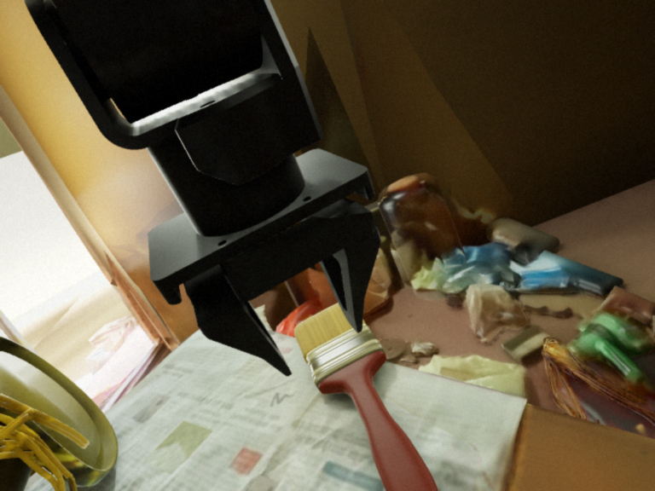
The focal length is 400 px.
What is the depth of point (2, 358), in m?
0.31
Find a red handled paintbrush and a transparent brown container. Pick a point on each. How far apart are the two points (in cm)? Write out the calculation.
Red handled paintbrush: at (344, 366), depth ≈ 28.3 cm
Transparent brown container: at (420, 245), depth ≈ 164.6 cm
Difference in the image plane ≈ 37.8 cm
Depth difference = 164.6 - 28.3 = 136.3 cm
Distance = √(difference in the image plane² + depth difference²) = √(37.8² + 136.3²) = 141.4 cm
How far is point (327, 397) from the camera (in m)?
0.28
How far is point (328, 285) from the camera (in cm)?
189.0
